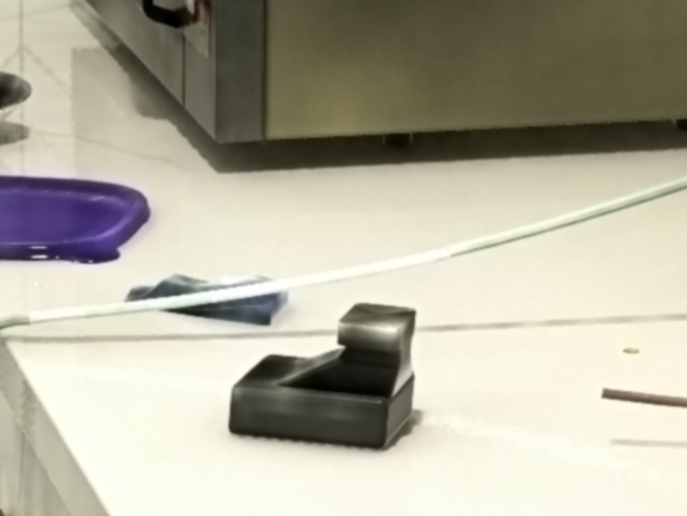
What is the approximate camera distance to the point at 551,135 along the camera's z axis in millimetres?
2641

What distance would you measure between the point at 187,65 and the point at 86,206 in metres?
0.195

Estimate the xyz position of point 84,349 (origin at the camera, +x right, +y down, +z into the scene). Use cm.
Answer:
(-15.1, 5.3, 212.9)

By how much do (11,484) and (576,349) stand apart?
0.364 metres

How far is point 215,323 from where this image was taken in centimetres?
218.4

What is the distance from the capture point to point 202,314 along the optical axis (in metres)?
2.194

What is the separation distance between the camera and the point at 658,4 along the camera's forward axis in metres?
2.554

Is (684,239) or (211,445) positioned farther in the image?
(684,239)

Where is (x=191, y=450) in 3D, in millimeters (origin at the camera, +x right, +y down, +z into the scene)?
(-81, 103, 1959)

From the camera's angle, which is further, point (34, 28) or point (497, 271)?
point (34, 28)

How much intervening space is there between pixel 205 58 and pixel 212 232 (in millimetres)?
182

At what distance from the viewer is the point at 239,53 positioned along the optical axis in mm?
2484

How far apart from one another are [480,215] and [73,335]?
0.377 metres

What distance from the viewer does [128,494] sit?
6.206 ft

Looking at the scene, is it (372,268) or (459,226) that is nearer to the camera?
(372,268)

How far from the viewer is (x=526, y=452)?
6.449 ft

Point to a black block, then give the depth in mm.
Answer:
(355, 407), 1960 mm

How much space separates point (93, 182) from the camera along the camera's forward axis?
8.064 ft
